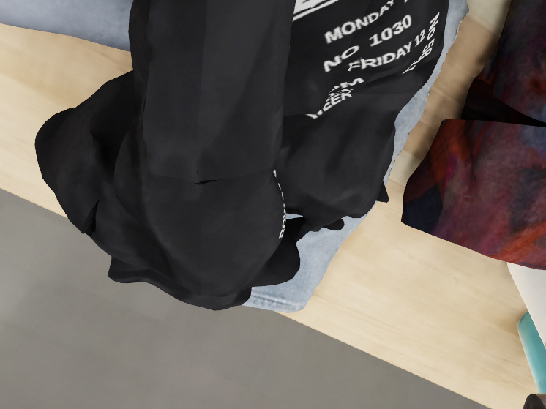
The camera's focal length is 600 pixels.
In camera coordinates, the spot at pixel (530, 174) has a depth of 34 cm.
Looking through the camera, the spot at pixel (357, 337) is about 59 cm away.
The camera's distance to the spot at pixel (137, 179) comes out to 25 cm.
